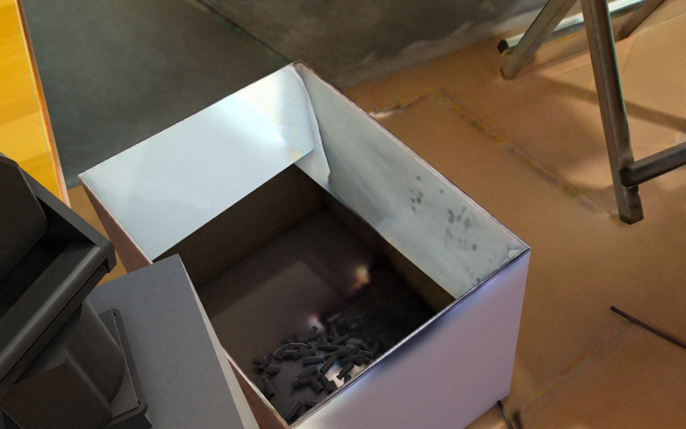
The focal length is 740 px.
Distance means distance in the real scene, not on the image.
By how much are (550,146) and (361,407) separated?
63.9 centimetres

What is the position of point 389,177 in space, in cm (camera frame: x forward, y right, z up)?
(81.6, 5.1, 4.1)

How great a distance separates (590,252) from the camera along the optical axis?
100.5cm

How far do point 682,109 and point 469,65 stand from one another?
1.150 feet

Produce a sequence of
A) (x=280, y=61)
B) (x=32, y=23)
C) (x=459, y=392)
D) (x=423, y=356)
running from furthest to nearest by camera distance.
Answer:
(x=280, y=61) > (x=32, y=23) > (x=459, y=392) > (x=423, y=356)

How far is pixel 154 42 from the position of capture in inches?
42.76

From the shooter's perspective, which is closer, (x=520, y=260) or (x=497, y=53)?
(x=520, y=260)

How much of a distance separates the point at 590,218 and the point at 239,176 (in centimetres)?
50.1

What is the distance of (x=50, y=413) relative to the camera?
32.0cm

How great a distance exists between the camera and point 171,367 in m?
0.383

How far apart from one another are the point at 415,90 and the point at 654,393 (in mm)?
624

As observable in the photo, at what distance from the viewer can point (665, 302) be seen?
94.3 centimetres

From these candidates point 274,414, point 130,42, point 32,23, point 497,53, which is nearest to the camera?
point 274,414

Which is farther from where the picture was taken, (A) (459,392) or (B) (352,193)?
(B) (352,193)

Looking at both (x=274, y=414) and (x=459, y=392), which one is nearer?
(x=274, y=414)

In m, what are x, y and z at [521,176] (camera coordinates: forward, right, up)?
(1.108, 0.268, 0.057)

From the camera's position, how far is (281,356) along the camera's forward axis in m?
0.887

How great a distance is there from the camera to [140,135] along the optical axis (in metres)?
1.191

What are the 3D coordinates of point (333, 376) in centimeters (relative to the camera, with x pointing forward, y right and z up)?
(84.3, -1.1, -18.5)

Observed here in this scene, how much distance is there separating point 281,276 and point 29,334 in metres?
0.737

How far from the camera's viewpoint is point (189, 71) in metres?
1.144

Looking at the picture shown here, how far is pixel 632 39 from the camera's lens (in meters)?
1.287

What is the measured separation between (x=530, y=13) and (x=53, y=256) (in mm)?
1180
